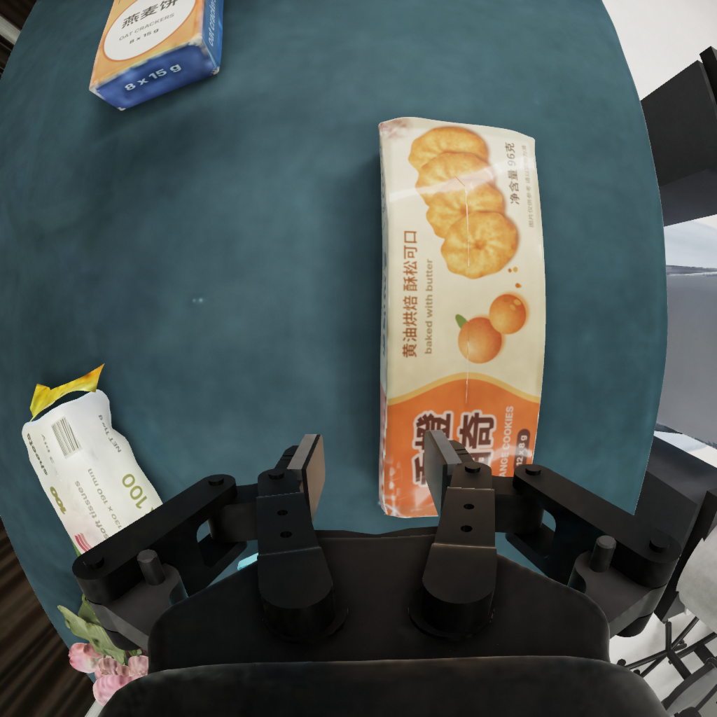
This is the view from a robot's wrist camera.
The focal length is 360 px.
> Which sits closer to the camera, point [226, 556] or the orange biscuit box at [467, 319], in this frame?
point [226, 556]
> What distance is point [468, 157] from the camera at?
about 6.6 inches
> How far off is point [394, 358] from whoever took this picture?
about 7.1 inches
> Find the distance between point [141, 683] and the camera.
about 0.8 inches
> I'd like the distance from the camera to point [715, 194].
about 10.3 inches
> What's the camera depth reading for point [456, 346]?
about 7.1 inches
> i need the depth for point [645, 588]
about 1.9 inches
